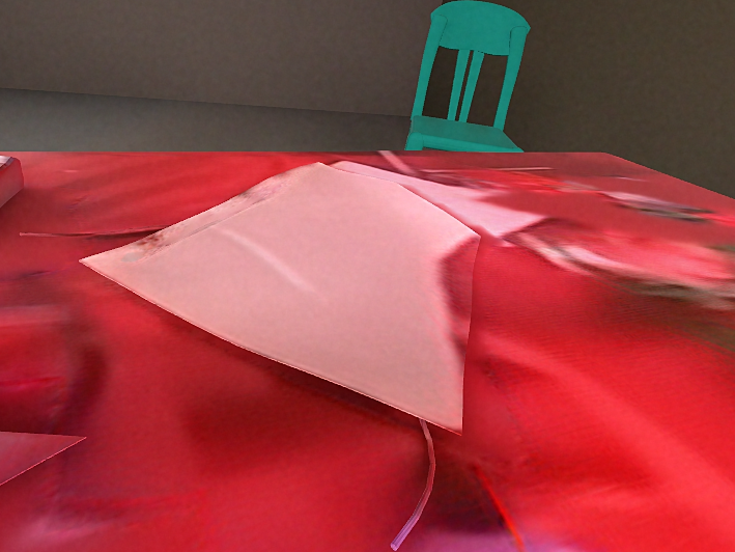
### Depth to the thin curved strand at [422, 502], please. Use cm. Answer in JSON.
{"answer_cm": 9.7}

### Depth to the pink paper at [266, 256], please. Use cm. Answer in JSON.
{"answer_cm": 18.9}

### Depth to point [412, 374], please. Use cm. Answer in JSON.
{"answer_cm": 12.9}

